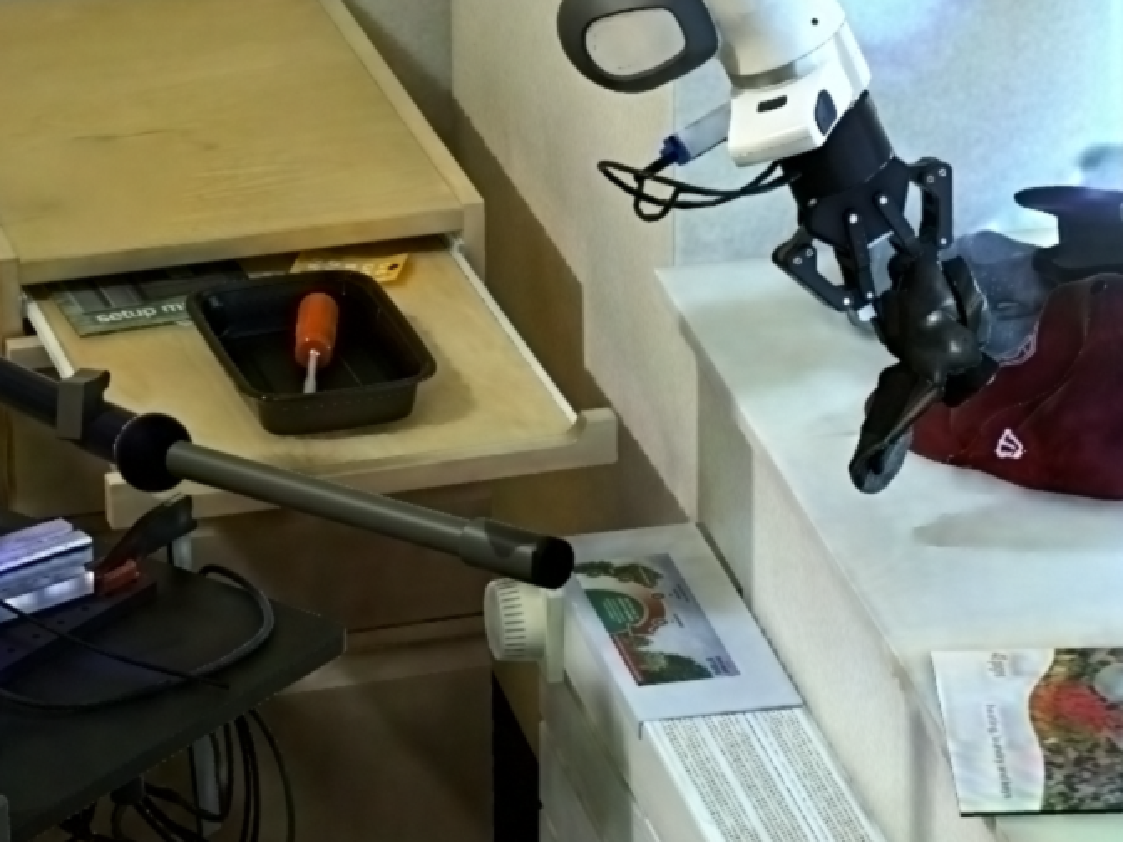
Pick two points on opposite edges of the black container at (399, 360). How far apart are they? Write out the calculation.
Real span ≈ 15.5 cm
Edges: (219, 365), (419, 336)
Apparent span = sqrt((419 - 219)^2 + (365 - 336)^2) = 202 px
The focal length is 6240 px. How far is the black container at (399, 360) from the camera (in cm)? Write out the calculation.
Distance = focal length * real span / apparent span = 6240 * 15.5 / 202 = 478.8 cm
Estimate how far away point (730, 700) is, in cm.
443.8
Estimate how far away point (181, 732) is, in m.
4.11
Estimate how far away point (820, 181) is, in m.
4.15
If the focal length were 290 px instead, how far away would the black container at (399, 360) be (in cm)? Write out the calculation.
Distance = focal length * real span / apparent span = 290 * 15.5 / 202 = 22.3 cm
